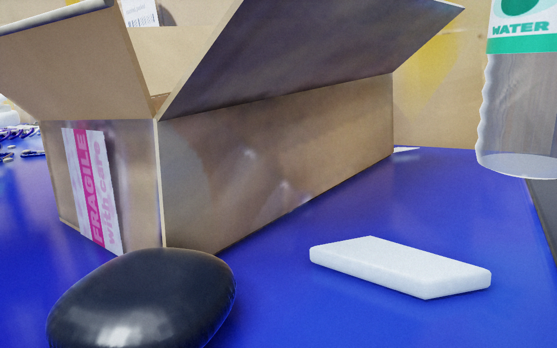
What's the depth to the surface at 126,163? In centimeters, please.
=> 13.6 cm
quick q: the surface at 5,79 farther from cam than the white eraser at 412,273? Return a boolean.
=> true
From the camera's point of view, is the surface at 534,256 or the surface at 148,343 farther away?
=> the surface at 534,256
Which is closer to the camera if you compare the surface at 116,175 and the surface at 93,67?
=> the surface at 93,67
If you stretched a string from the surface at 534,256 straight to the white eraser at 412,273, how long would it be? In centimeters, please.
=> 5.4 cm
At what distance from the camera does the surface at 150,336 appear? In centimeters, please.
=> 8.2 cm
Checking: how far is the surface at 126,163 from the surface at 116,175? In centimeters, please.
=> 1.0 cm
